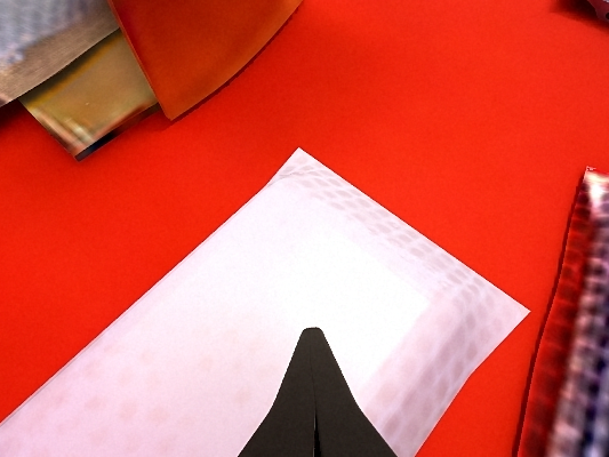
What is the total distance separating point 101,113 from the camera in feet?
0.816

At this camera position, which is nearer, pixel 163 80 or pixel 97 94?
pixel 163 80

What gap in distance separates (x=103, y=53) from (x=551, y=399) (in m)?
0.304

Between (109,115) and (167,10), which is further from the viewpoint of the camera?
(109,115)

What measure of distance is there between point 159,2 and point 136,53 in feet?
0.085

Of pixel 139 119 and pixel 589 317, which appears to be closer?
pixel 589 317

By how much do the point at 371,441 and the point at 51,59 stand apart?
0.272 m

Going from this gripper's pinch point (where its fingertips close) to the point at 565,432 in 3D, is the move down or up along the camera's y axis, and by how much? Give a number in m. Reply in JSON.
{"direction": "down", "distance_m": 0.047}

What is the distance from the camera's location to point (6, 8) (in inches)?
9.54

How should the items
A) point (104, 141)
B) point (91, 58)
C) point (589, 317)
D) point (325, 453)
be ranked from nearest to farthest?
point (325, 453) < point (589, 317) < point (104, 141) < point (91, 58)

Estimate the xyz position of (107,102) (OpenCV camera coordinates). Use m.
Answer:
(-0.115, -0.074, 0.253)

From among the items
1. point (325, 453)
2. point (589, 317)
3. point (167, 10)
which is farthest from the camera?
point (167, 10)

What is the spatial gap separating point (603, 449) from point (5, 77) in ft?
1.073

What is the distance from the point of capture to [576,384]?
0.171 m

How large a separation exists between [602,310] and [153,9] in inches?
9.53

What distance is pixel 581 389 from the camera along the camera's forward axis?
16.9 centimetres

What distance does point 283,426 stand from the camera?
0.071 m

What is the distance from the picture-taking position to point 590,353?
175 mm

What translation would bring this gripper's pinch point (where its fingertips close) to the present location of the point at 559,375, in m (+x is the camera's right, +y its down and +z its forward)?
(0.102, 0.030, 0.064)

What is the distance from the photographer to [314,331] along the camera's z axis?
0.105 m

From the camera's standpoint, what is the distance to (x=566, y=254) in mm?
207

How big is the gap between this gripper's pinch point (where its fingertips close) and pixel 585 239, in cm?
16.5

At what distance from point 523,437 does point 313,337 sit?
0.394ft

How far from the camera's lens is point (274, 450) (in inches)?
2.57

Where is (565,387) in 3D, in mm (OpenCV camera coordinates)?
(104, 64, 173)

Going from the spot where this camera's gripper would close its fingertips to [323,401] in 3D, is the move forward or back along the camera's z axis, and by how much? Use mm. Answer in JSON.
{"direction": "back", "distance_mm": 36}

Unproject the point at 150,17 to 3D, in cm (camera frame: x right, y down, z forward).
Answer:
(-7.4, -10.0, 20.6)
